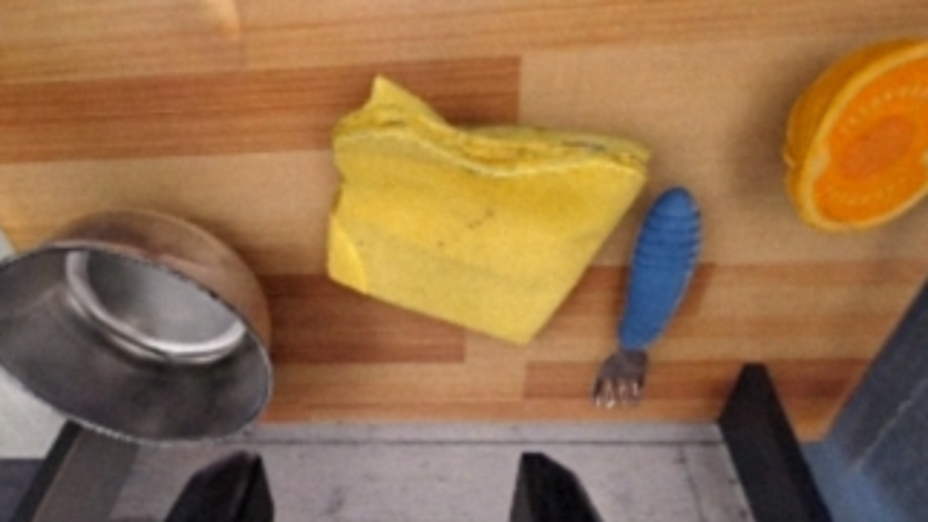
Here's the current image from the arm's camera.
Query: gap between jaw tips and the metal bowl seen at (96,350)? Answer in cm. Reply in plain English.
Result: The metal bowl seen at (96,350) lies roughly 23.0 cm from the fingertips.
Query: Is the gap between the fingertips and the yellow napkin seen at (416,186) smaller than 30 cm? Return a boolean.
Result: true
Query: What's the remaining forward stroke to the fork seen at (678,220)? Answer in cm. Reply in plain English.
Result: The fingertips would draw level with the fork seen at (678,220) after a forward move of 12.5 cm.
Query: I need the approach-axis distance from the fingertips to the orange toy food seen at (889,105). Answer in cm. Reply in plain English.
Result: Projected onto the approach axis, the distance from the fingertips to the orange toy food seen at (889,105) comes to 10.2 cm.
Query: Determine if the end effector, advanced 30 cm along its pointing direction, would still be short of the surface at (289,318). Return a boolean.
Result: false
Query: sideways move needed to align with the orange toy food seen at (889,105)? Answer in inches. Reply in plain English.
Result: The side-to-side move that centers the gripper on the orange toy food seen at (889,105) is 5.7 in right.
